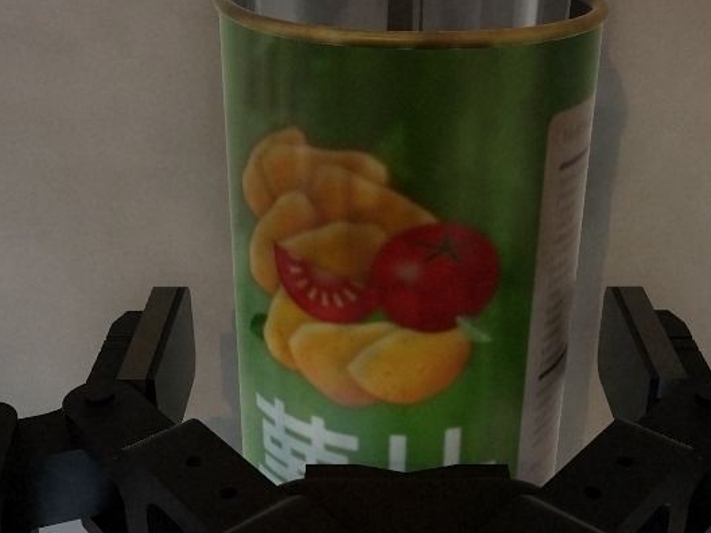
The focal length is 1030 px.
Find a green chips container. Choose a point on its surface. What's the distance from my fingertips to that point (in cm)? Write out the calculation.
Where the fingertips would meet: pixel (396, 310), depth ≈ 22.0 cm
Green chips container: pixel (469, 202), depth ≈ 16.2 cm
Ahead = object depth - fingertip depth = 16.2 - 22.0 = -5.8 cm
Right of the fingertips ≈ 1.0 cm
Down from the fingertips ≈ -2.0 cm
Straight-line distance = √(ahead² + right² + down²) = √((-5.8)² + 1.0² + (-2.0)²) = 6.2 cm
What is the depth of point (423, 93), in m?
0.154
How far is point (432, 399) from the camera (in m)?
0.177
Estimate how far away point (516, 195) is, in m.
0.165
